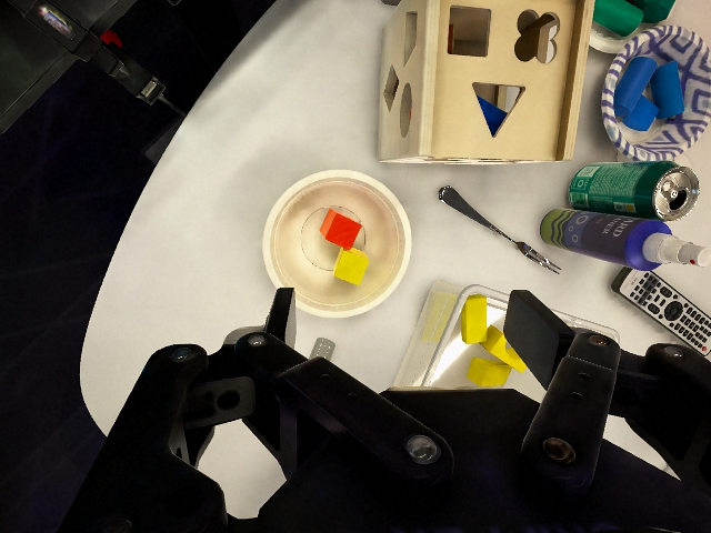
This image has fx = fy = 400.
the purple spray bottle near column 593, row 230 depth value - 16.6 inches
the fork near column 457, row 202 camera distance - 18.9 inches
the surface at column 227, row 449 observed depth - 19.7 inches
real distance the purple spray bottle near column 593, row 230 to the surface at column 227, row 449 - 19.8 inches
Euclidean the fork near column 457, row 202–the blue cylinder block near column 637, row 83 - 9.6 inches
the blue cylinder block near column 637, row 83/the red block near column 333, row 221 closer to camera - the red block
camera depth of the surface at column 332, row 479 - 2.8 inches
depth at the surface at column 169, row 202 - 16.7 inches
